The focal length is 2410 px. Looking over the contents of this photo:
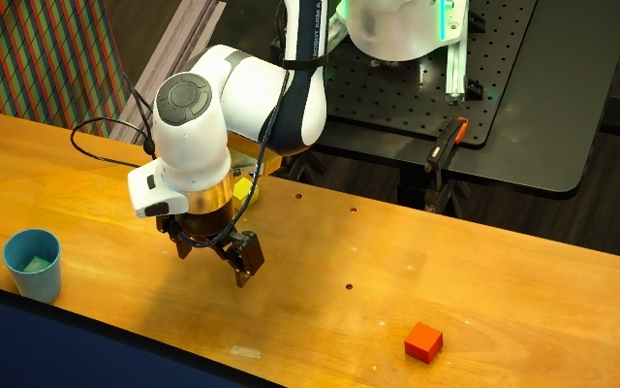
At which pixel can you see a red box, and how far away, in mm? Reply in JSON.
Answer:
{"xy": [425, 337], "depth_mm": 3136}

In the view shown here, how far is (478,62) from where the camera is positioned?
11.355ft

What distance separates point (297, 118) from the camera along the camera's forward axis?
114.07 inches

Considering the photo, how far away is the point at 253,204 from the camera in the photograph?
3.34 metres

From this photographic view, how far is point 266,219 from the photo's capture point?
10.887ft

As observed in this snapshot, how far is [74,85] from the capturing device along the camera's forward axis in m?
4.09

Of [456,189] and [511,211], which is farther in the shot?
[511,211]

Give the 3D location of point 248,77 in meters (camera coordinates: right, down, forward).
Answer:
(-0.075, -0.141, 2.923)

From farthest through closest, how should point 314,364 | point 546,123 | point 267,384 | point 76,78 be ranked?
1. point 76,78
2. point 546,123
3. point 314,364
4. point 267,384

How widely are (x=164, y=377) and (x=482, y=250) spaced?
1.11 metres

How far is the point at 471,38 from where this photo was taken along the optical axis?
3492 mm

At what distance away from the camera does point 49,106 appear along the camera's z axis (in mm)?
4009

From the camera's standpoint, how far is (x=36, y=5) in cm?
389.2

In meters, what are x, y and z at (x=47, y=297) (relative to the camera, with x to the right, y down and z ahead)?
(-0.352, 0.138, 3.236)

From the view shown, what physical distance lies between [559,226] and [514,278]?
99.9cm

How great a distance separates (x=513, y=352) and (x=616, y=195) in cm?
114.8

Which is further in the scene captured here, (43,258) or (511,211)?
(511,211)

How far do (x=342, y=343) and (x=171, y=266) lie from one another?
0.27 meters
